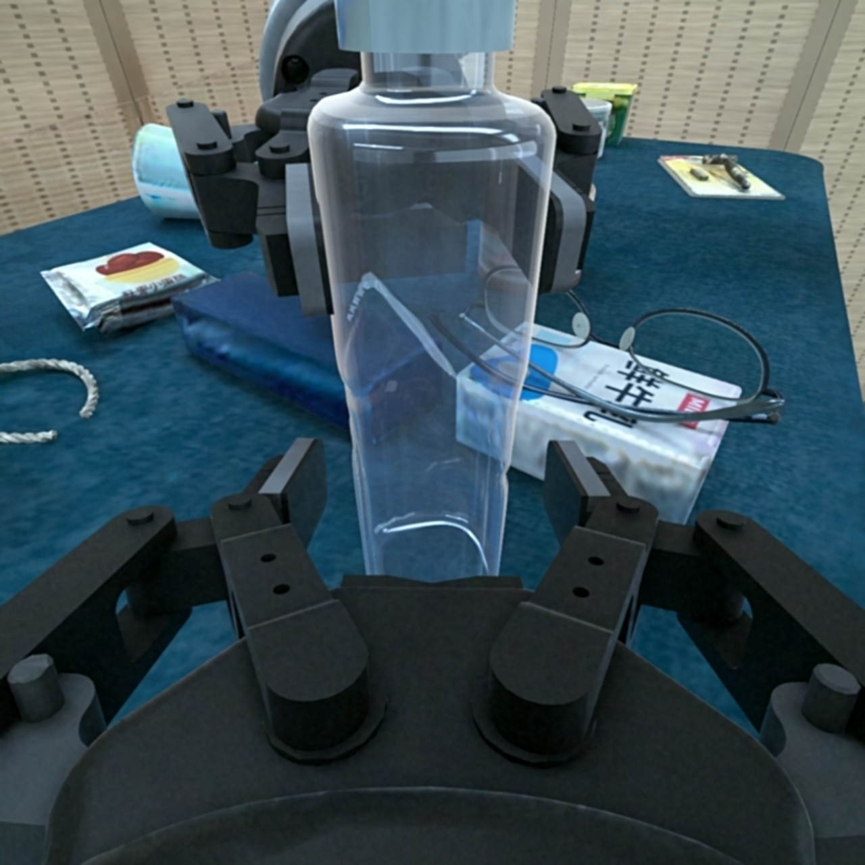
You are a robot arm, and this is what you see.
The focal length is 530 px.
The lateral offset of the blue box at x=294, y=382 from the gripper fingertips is 7.2 cm left.
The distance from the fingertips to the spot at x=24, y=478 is 20.5 cm.
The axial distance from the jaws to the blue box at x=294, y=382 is 11.6 cm.
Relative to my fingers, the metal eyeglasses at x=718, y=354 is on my right.
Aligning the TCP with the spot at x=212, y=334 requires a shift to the left.
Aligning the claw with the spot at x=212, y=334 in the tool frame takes 12.6 cm left and 1.2 cm up.
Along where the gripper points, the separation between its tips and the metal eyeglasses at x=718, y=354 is 5.1 cm.
